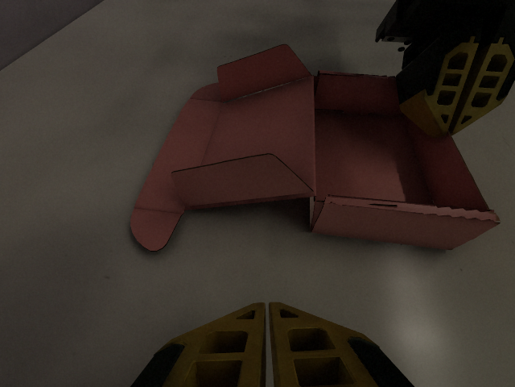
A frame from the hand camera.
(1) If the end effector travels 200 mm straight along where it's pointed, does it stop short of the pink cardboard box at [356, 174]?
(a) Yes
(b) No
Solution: b
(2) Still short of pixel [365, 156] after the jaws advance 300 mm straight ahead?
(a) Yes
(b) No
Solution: b
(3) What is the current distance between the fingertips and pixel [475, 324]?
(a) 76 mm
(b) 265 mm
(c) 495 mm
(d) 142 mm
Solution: d
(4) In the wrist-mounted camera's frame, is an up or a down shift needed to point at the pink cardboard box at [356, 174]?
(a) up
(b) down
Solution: a
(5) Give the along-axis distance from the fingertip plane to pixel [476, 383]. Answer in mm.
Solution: 15 mm.
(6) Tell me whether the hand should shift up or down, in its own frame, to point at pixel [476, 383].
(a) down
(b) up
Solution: a
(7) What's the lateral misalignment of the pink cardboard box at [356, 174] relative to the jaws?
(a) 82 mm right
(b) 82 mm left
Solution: a
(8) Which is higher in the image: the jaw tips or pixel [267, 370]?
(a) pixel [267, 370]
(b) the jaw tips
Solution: b
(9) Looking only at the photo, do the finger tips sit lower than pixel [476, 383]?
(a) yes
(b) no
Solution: b
